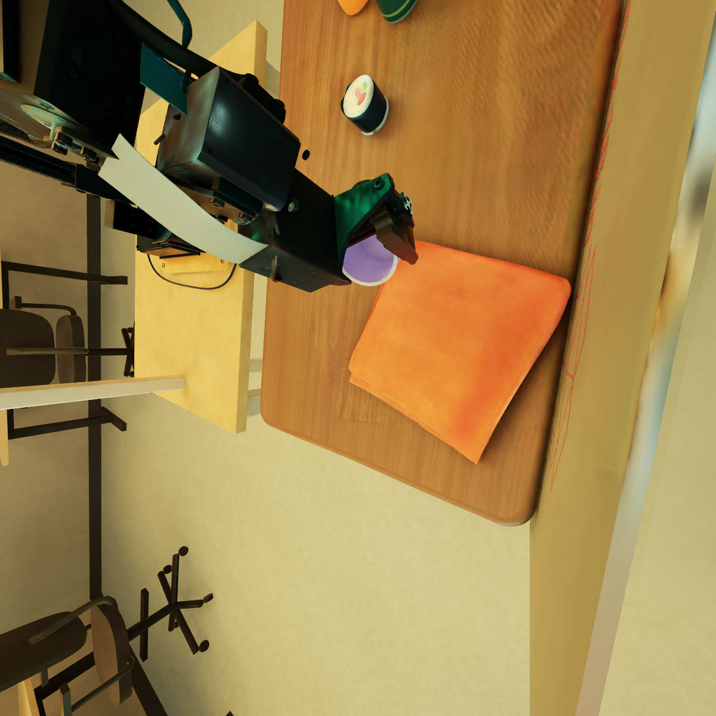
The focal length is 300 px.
In this picture, how far from the camera is the orange folded cloth seen at column 453, row 330?
Answer: ~246mm
How much farther away does the point at column 517, row 23 sit than the point at column 632, row 494?
Answer: ~149mm
Range to the point at column 440, row 298?
Answer: ~251mm
If I'm looking through this camera, how far away is the point at column 115, row 61?
Answer: ~94mm
How much distance separates the camera from the point at column 359, row 333?
Answer: ~310mm
